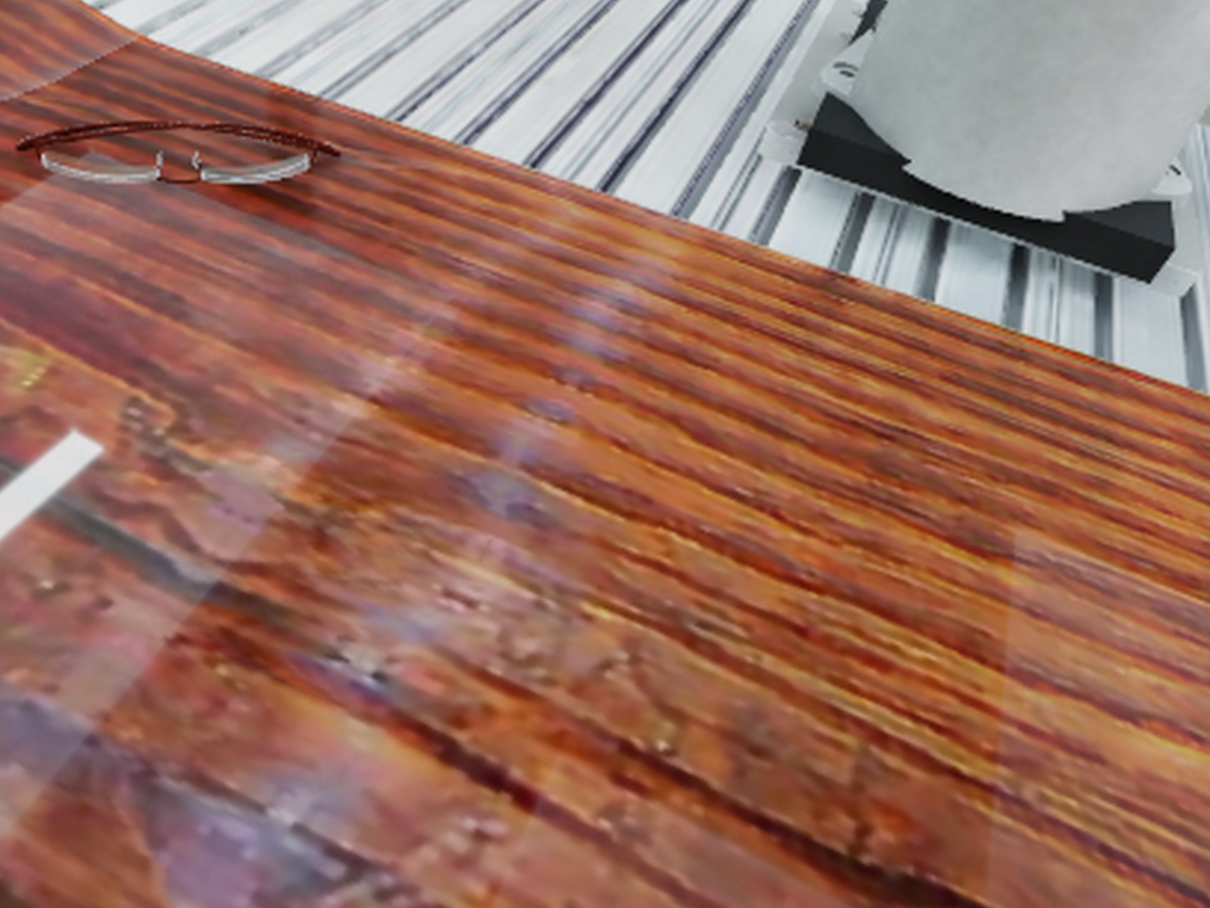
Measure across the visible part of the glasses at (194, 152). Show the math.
True size ≈ 13.9 cm
Edges: (36, 152), (343, 152)
Apparent size = 343 - 36 = 307 px
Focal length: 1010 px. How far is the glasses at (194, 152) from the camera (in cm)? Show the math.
Depth = focal length × true size / apparent size = 1010 × 13.9 / 307 = 45.7 cm
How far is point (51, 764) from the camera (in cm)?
26.6
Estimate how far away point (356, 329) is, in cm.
40.5
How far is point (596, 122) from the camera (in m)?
0.555
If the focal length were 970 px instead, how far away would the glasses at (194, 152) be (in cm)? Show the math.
Depth = focal length × true size / apparent size = 970 × 13.9 / 307 = 43.9 cm
